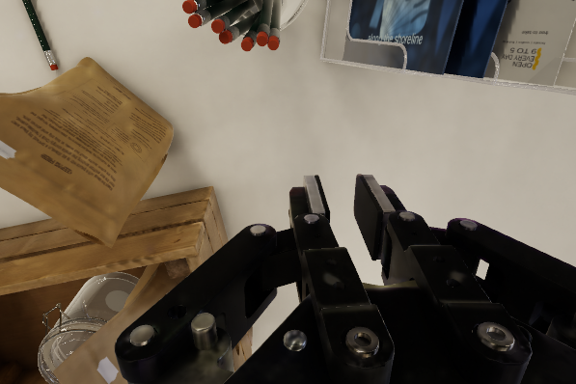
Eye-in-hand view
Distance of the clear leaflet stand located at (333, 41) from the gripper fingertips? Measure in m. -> ~0.235m.
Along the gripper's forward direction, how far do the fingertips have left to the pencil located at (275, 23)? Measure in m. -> ~0.096m.
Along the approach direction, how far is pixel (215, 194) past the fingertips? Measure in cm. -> ~23.7cm.
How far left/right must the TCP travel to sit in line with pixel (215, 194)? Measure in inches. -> Left 3.8in.
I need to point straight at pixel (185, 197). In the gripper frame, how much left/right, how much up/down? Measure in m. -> Left 0.126m, then down 0.108m.
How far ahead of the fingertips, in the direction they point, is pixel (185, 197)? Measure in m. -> ~0.216m.
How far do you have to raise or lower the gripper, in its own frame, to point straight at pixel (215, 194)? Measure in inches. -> Down 4.6in.
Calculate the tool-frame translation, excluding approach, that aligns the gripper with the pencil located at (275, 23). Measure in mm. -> Left 26mm, then up 71mm.
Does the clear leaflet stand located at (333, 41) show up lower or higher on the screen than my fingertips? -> Higher.
